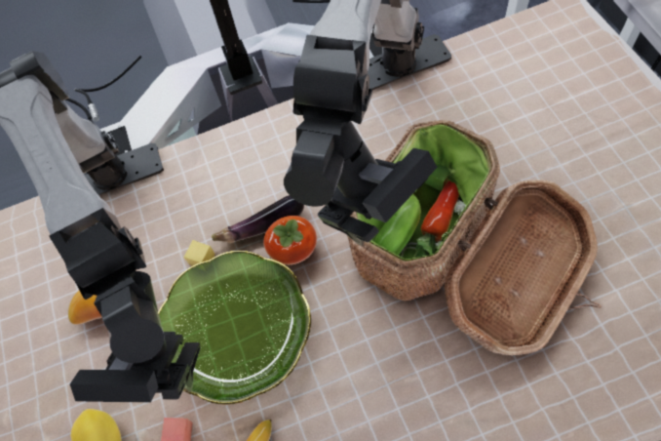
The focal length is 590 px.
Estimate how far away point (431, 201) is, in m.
1.011
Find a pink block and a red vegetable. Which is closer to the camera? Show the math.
Pink block: at (181, 436), depth ≈ 86.2 cm
Red vegetable: at (435, 219), depth ≈ 95.1 cm
Comparison: 86.2 < 95.1
Closer: pink block
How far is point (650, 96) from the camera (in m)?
1.059
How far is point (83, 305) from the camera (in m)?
0.955
